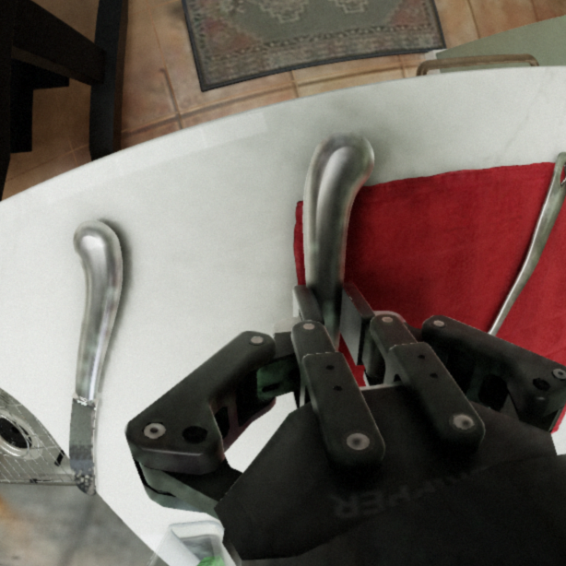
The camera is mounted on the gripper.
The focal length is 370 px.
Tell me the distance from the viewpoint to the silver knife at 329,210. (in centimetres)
About 14.2 cm
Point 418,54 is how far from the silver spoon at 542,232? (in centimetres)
About 106.3 cm
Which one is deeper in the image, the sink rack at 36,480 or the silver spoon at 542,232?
The sink rack
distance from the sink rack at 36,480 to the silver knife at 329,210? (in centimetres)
About 74.2 cm
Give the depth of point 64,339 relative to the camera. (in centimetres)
About 18.5 cm
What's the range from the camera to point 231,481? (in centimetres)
About 7.4 cm
